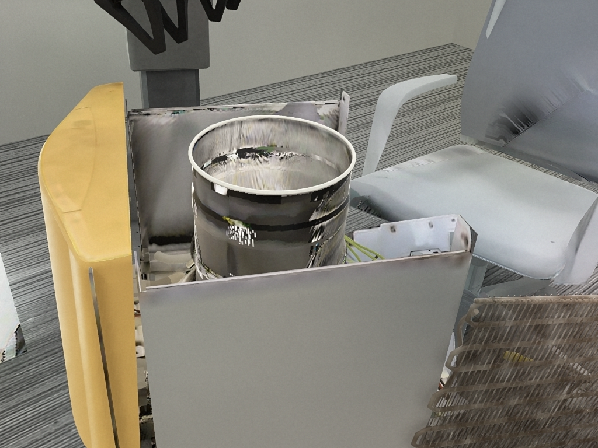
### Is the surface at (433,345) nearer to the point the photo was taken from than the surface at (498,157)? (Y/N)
Y.

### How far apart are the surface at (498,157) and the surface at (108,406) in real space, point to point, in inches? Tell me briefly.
Just about 52.9 inches.

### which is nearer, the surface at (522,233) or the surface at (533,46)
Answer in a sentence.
The surface at (522,233) is in front.

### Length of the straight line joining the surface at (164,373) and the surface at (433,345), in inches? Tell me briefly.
Looks like 8.7 inches.

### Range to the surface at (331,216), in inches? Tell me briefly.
Around 20.1 inches.

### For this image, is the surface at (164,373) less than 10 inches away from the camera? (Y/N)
N.

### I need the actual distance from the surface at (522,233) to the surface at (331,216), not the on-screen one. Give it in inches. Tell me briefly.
Around 31.3 inches.

